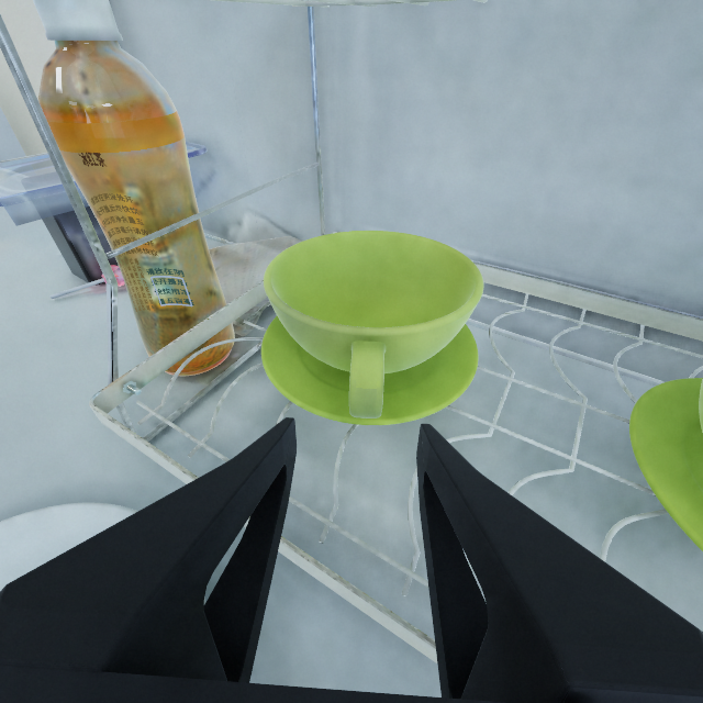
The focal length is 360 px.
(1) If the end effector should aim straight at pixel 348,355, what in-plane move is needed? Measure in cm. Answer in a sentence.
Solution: The end effector points straight at pixel 348,355 after shifting 0.6 centimeters to the left and 0.3 centimeters up.
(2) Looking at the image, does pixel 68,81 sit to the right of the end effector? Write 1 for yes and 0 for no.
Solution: 0
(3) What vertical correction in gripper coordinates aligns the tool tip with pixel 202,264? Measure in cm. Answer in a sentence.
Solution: The TCP, moving up or down in the gripper frame to center on pixel 202,264, needs to go 1.6 centimeters up.
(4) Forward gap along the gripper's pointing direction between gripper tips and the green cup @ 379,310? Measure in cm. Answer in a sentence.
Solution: The remaining forward travel before the fingers are even with the green cup @ 379,310 is 12.6 centimeters.
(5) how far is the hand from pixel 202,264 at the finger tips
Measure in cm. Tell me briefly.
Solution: Distance from the fingertips to pixel 202,264: 17.9 centimeters.
